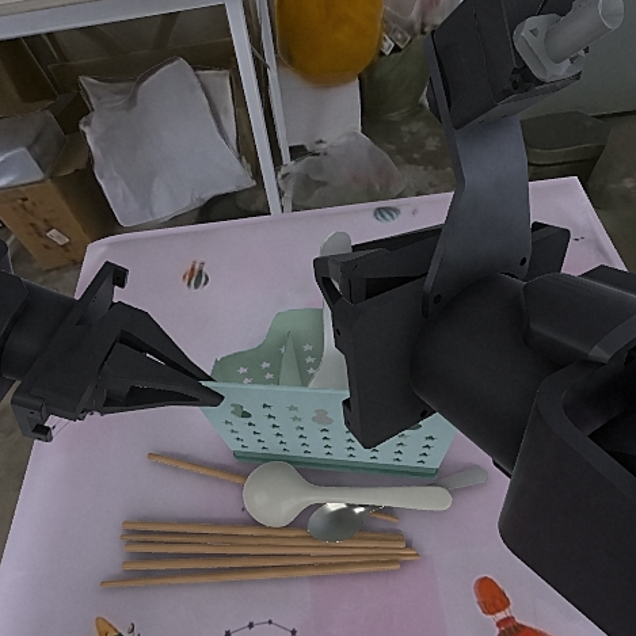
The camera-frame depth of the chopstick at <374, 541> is 28.9 cm.
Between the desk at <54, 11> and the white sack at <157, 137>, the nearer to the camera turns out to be the desk.
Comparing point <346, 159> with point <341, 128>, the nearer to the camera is point <346, 159>.
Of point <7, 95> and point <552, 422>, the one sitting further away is point <7, 95>.
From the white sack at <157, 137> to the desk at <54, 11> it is 57.7 cm.
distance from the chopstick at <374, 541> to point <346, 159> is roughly 132.4 cm
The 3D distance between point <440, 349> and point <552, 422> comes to 4.6 cm.
